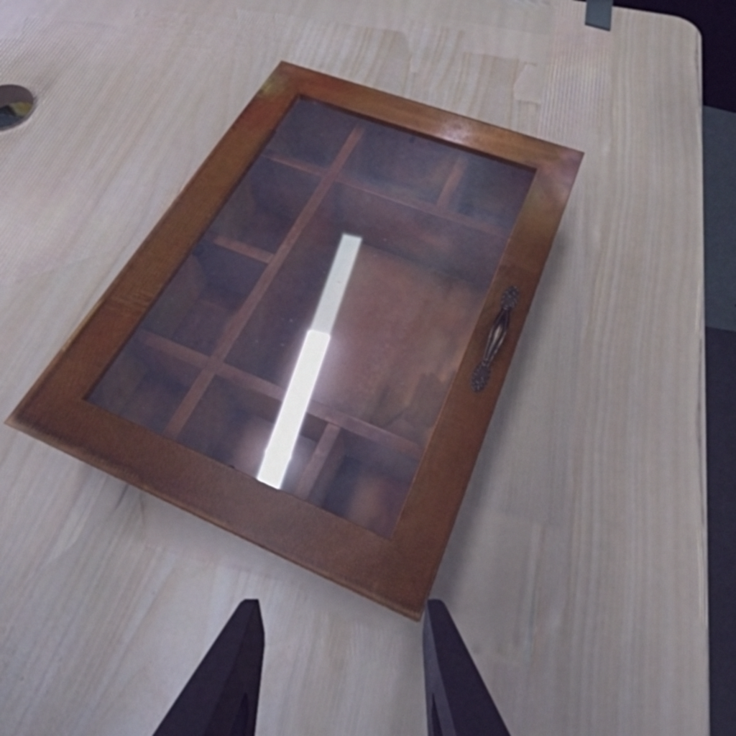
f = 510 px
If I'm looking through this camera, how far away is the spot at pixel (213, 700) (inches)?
around 2.9 inches
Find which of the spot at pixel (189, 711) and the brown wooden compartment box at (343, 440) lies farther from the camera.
the brown wooden compartment box at (343, 440)
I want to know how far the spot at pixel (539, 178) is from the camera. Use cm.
around 27.7 centimetres
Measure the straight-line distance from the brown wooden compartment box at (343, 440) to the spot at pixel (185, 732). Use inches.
around 6.0 inches
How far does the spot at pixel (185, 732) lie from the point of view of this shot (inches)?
around 2.7 inches
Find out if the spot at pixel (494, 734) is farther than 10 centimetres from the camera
no
